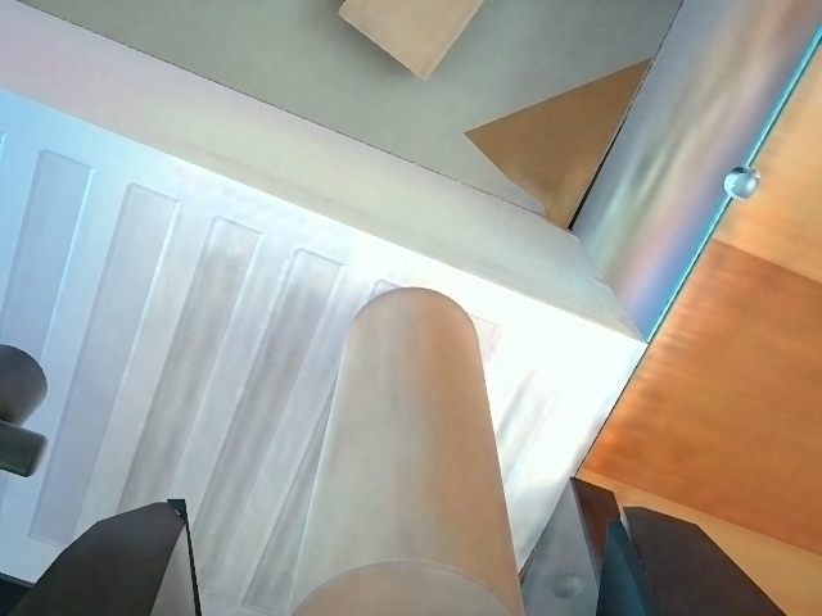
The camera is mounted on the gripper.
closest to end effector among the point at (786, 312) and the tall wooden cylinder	the tall wooden cylinder
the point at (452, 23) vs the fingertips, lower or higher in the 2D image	higher
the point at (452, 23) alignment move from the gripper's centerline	right: 12 millimetres, up: 71 millimetres
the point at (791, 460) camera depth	185 millimetres
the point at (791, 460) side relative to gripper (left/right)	right
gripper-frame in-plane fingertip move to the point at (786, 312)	right: 82 millimetres, up: 14 millimetres
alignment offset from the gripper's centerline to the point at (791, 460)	right: 89 millimetres, down: 23 millimetres
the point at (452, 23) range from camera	210 millimetres
